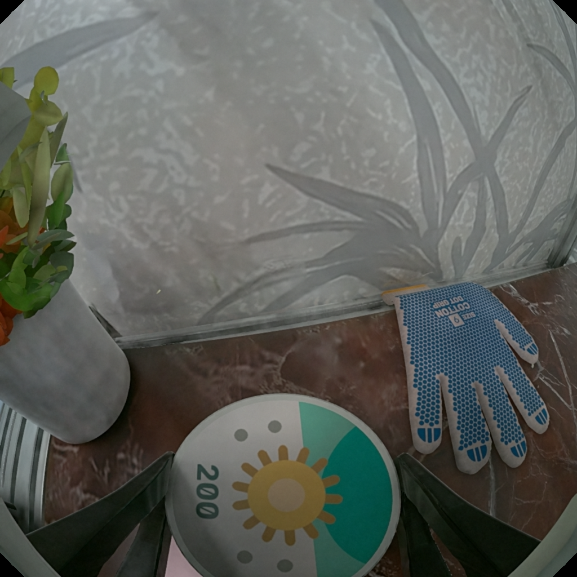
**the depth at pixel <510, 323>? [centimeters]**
19.2

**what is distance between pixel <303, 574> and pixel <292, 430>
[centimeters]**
5.4

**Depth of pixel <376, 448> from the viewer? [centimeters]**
8.1

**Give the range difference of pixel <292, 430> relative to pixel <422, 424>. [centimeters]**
-5.5

